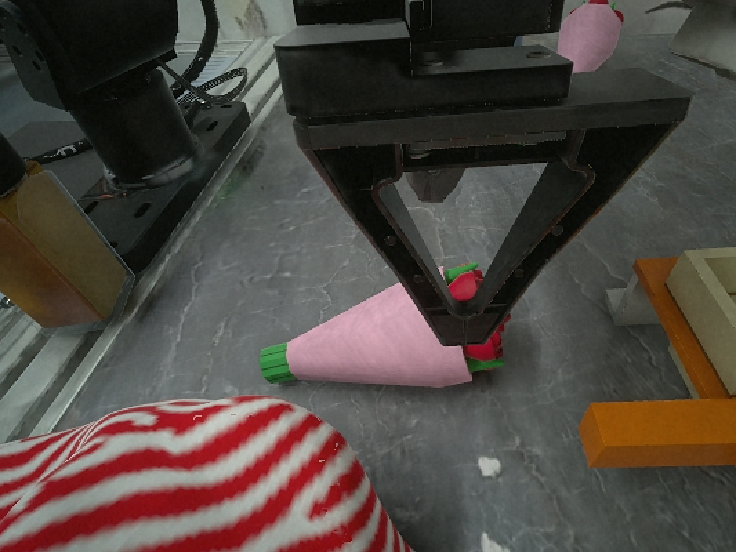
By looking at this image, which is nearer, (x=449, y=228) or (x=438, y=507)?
(x=438, y=507)

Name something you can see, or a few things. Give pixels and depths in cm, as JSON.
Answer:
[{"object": "small jar", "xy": [17, 249], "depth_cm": 20.4}]

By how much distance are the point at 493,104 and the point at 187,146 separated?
30.0cm

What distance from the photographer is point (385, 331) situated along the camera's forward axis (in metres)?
0.177

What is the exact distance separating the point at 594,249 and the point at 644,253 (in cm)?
2.7

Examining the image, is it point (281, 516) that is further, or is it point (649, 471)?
point (649, 471)

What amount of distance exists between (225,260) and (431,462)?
18.1cm

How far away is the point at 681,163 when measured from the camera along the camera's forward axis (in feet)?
0.947

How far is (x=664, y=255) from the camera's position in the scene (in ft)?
0.772

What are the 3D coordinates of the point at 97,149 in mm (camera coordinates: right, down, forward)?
(-182, -85, 300)

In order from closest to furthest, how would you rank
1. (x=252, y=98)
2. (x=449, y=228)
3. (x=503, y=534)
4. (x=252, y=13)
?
(x=503, y=534) → (x=449, y=228) → (x=252, y=98) → (x=252, y=13)

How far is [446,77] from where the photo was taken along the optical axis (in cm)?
6.6

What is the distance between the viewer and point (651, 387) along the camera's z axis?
0.186m

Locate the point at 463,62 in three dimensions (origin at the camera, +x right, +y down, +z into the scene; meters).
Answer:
(0.016, -0.036, 0.071)

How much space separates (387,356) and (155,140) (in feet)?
0.754

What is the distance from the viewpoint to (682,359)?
0.496ft

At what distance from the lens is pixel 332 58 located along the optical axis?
2.56 inches

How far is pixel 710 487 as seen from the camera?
0.157 meters
